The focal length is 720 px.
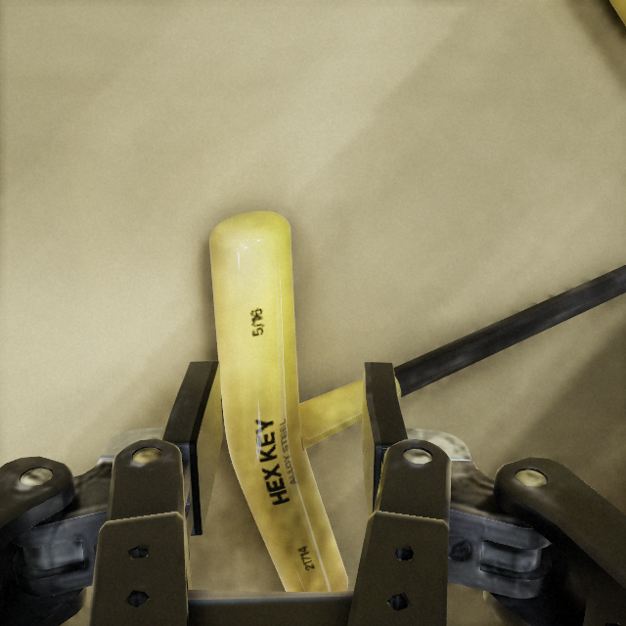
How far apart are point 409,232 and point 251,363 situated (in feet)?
0.219

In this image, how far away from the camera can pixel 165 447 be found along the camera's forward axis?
129mm

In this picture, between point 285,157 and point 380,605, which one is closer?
point 380,605

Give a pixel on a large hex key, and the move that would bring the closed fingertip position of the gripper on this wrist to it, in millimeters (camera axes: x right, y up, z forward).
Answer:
[254,438], offset (-10, -13, 17)

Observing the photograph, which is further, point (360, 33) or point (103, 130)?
point (360, 33)

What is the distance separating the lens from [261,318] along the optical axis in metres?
0.178

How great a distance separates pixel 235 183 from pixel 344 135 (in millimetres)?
34

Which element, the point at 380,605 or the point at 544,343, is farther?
the point at 544,343

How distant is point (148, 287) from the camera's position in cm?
18.3

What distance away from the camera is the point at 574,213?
248 millimetres

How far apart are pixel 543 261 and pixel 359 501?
10.3 cm

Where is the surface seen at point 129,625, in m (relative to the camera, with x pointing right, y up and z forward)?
(-0.022, -0.037, 0.087)

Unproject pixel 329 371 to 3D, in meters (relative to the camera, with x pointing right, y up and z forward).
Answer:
(0.005, -0.018, 0.220)

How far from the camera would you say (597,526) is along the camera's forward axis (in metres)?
0.110

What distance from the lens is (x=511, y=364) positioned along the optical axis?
0.848 ft

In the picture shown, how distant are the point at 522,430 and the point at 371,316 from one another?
0.305 feet

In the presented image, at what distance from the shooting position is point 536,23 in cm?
21.2

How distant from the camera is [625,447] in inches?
12.29
